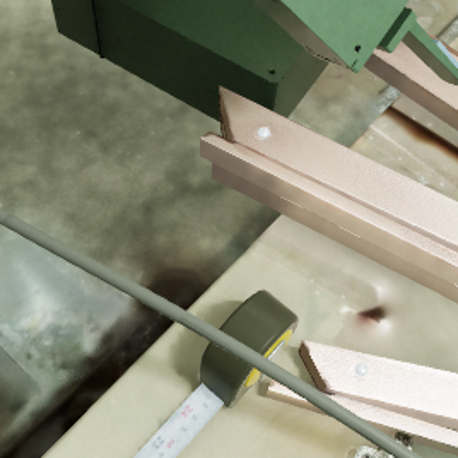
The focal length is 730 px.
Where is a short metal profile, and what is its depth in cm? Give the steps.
Pixel: (358, 383)
Opposite edges: (435, 449), (452, 372)
Apparent span = √((452 − 435)² + (449 − 372)²) = 79 px
Real span ≈ 4.9 cm
Distance = focal length × real span / apparent span = 730 × 4.9 / 79 = 45.3 cm
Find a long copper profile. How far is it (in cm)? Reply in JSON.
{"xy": [299, 173], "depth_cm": 50.8}
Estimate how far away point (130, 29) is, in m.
1.344
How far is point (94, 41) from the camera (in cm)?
144.5
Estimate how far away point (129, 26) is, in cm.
133.9
